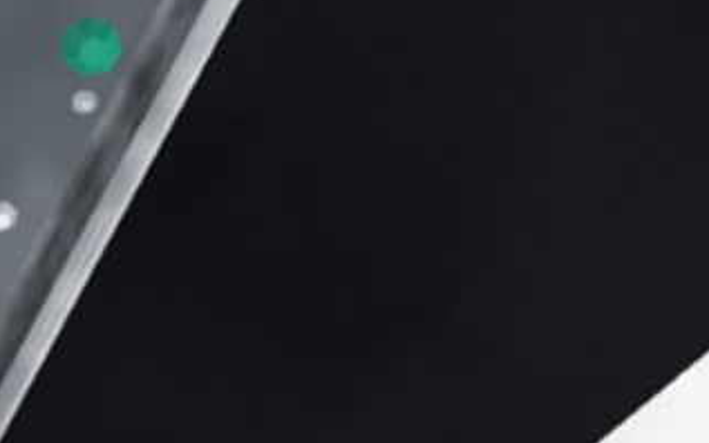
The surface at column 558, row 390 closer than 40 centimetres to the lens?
yes
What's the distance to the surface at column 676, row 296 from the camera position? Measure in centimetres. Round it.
19
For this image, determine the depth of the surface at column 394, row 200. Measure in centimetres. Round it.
17
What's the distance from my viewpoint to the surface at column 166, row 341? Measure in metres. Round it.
0.16
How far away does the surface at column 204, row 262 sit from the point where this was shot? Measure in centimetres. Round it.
16
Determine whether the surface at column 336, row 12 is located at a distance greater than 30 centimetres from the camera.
no
